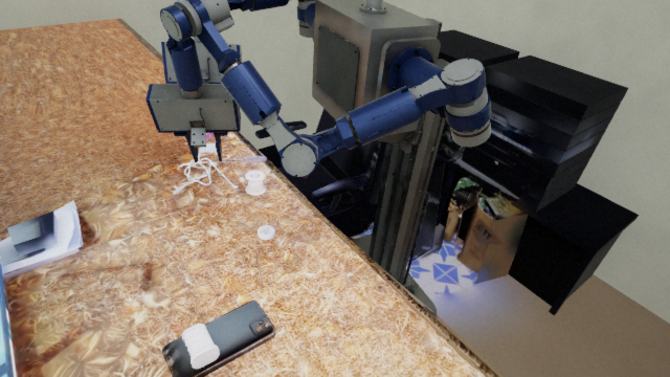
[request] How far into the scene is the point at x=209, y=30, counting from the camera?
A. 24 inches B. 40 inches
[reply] A.
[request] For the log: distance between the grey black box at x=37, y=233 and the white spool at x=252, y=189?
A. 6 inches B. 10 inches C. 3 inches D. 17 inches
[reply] D.
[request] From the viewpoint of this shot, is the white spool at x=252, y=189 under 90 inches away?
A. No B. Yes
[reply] B.
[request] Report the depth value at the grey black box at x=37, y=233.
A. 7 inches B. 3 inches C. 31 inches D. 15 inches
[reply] C.
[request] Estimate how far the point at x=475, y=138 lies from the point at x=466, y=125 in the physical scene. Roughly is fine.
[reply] 2 inches
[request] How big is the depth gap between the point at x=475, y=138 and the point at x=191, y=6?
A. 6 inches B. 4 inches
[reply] A.
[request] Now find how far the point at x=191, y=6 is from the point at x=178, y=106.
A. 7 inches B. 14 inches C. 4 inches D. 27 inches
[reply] A.
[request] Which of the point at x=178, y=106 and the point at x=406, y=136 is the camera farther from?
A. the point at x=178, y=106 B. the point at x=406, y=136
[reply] B.
